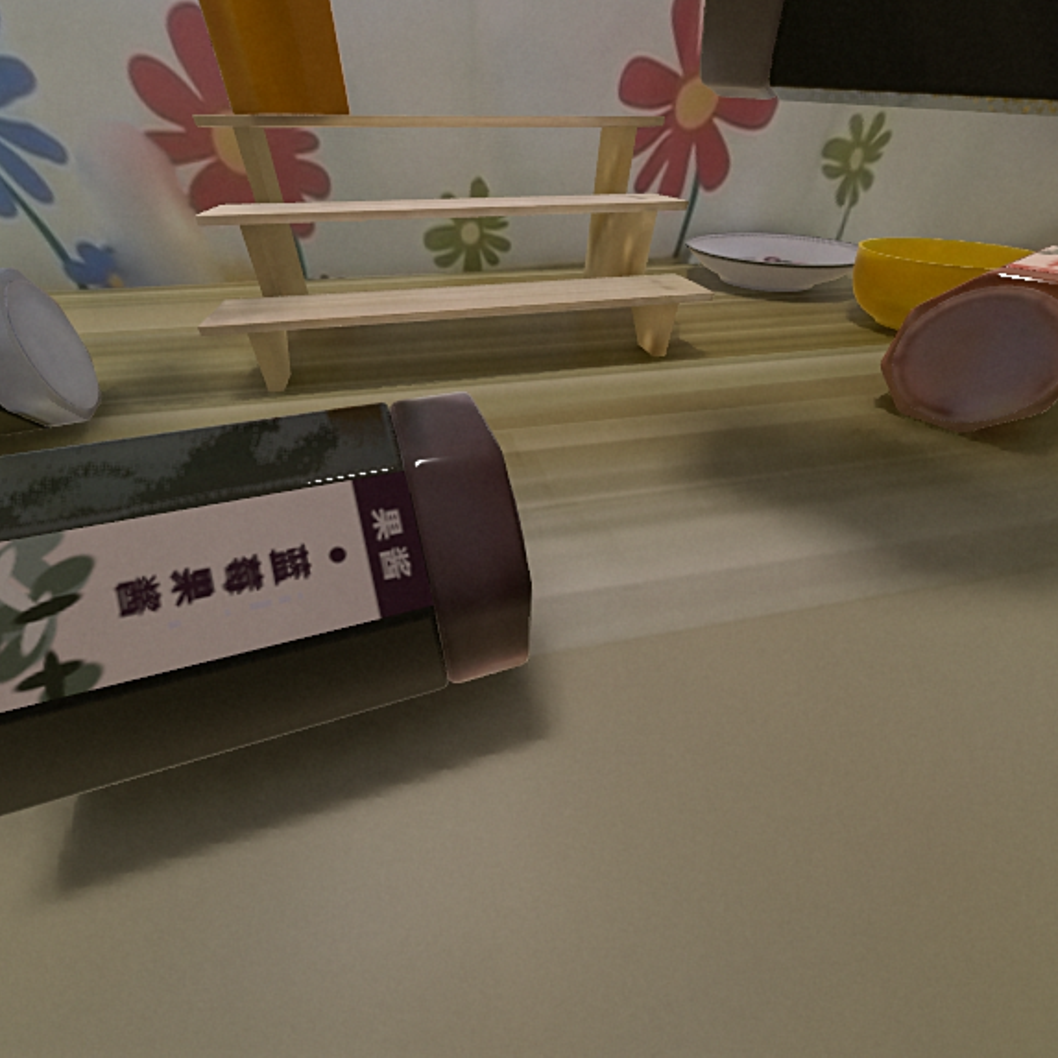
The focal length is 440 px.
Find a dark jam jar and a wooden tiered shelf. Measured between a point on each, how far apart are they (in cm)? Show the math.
Dark jam jar: at (174, 623), depth ≈ 7.4 cm
Wooden tiered shelf: at (285, 309), depth ≈ 25.9 cm
Offset in the image plane ≈ 16.3 cm
Depth offset = 25.9 - 7.4 = 18.5 cm
Straight-line distance = √(offset in the image plane² + depth offset²) = √(16.3² + 18.5²) = 24.7 cm
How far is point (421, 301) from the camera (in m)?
0.270
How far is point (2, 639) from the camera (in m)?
0.069
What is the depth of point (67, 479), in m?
0.082
